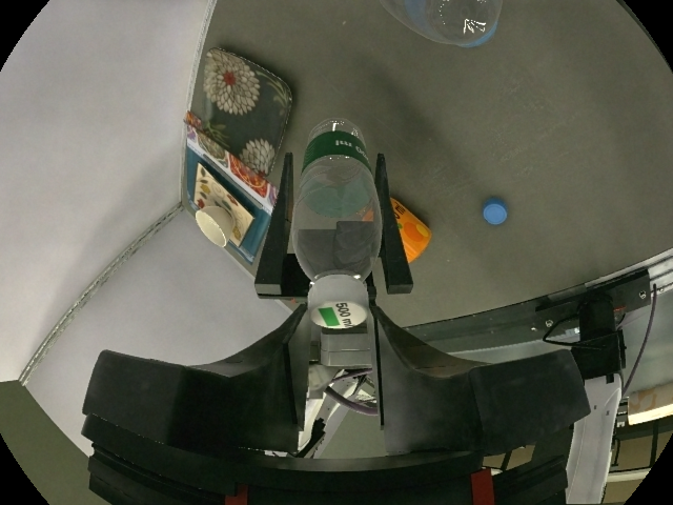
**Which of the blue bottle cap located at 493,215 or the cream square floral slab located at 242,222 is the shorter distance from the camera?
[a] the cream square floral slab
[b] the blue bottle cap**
b

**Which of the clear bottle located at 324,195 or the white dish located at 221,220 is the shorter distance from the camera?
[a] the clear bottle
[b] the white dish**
a

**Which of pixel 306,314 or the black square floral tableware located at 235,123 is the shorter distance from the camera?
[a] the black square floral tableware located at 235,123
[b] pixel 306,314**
b

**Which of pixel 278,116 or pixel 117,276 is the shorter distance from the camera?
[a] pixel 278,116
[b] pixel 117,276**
a

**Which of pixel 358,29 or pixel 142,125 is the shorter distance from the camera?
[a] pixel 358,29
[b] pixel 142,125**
a

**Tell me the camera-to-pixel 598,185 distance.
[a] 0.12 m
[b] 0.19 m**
b

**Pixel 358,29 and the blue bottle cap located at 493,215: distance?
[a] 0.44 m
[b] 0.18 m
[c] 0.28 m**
c

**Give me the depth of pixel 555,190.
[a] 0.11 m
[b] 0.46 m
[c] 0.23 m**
c

